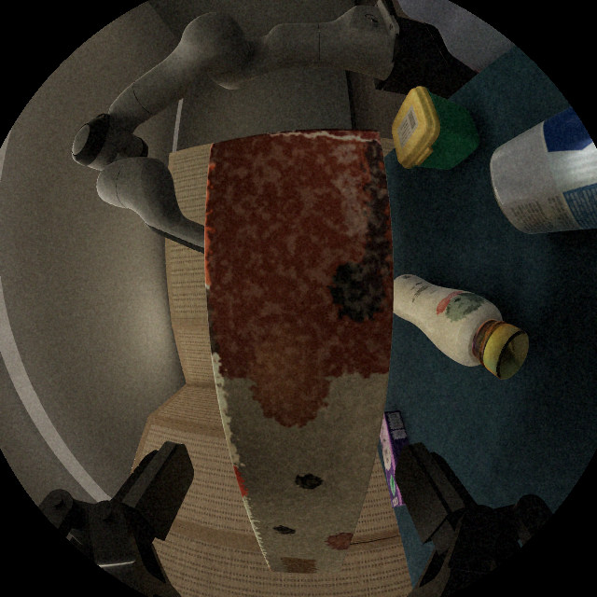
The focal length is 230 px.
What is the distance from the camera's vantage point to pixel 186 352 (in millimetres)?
1290

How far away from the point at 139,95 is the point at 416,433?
0.83m

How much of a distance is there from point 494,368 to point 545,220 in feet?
0.34

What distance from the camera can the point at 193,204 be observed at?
1.11 metres

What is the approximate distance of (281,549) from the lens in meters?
0.07

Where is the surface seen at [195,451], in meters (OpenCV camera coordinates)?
(-0.456, 0.679, 0.790)

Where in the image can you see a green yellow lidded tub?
[441,141]

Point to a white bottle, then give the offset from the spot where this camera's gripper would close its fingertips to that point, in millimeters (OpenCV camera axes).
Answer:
(442, 313), offset (129, -51, 98)

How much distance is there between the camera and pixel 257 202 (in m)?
0.05

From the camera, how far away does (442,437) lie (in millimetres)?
227

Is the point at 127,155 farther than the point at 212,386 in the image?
No

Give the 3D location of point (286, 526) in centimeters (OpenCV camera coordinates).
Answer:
(-0.5, 9.6, 6.3)

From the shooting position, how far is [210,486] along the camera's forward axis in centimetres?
67.1

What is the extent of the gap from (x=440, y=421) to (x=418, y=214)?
1.026 feet

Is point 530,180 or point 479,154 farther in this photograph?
point 479,154

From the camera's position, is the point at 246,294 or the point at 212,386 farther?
the point at 212,386

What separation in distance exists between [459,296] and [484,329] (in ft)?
0.14

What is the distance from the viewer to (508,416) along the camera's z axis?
0.410 ft

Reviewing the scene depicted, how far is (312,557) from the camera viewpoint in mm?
66
